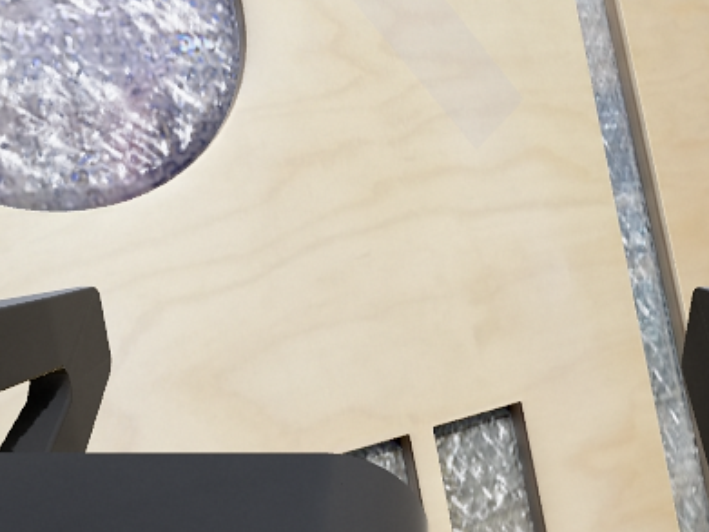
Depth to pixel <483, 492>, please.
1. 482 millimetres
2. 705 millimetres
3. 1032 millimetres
1
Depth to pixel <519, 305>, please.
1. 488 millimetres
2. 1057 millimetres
1
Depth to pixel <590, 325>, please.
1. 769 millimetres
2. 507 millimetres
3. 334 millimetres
2
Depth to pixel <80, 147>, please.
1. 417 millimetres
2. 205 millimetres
1
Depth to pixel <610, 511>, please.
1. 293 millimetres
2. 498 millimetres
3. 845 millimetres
2
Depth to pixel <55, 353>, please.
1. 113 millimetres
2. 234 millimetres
1
